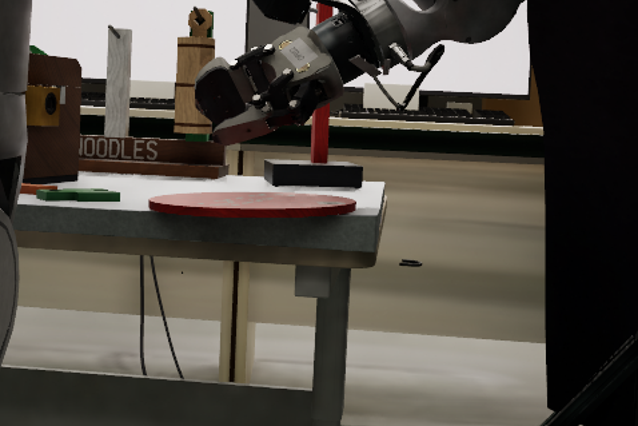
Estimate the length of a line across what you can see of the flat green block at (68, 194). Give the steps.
Physical size ≈ 7.1 cm
Edges: (36, 194), (120, 194)
Apparent size = 120 − 36 = 84 px
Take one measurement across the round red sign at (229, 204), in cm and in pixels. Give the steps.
Physical size ≈ 16.7 cm
Edges: (148, 204), (356, 204)
Apparent size = 356 − 148 = 208 px
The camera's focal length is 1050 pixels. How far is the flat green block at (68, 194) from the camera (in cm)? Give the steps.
Distance from the camera = focal length × physical size ÷ apparent size = 1050 × 7.1 ÷ 84 = 88.8 cm
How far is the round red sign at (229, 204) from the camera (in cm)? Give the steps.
Distance from the camera = focal length × physical size ÷ apparent size = 1050 × 16.7 ÷ 208 = 84.3 cm
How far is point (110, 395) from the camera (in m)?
1.261
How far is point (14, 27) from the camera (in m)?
0.636
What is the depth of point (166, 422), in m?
1.255
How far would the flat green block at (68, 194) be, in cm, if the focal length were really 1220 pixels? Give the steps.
Distance from the camera = focal length × physical size ÷ apparent size = 1220 × 7.1 ÷ 84 = 103.1 cm
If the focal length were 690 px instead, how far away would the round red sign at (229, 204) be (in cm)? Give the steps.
Distance from the camera = focal length × physical size ÷ apparent size = 690 × 16.7 ÷ 208 = 55.4 cm
